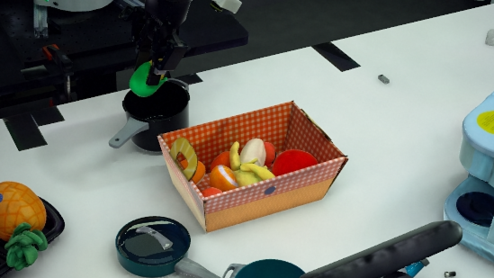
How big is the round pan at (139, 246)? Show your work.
Actual span ≈ 11.1 cm
Opposite edges: (116, 241), (190, 241)
Span in pixels = 190 − 116 = 74 px
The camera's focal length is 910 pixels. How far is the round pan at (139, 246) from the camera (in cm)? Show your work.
Depth = focal length × actual span ÷ span in pixels = 910 × 11.1 ÷ 74 = 136.5 cm
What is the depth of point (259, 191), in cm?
143.1
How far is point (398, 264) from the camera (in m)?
0.861
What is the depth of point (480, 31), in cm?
206.9
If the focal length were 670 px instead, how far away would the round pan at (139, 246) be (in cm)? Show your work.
Depth = focal length × actual span ÷ span in pixels = 670 × 11.1 ÷ 74 = 100.5 cm
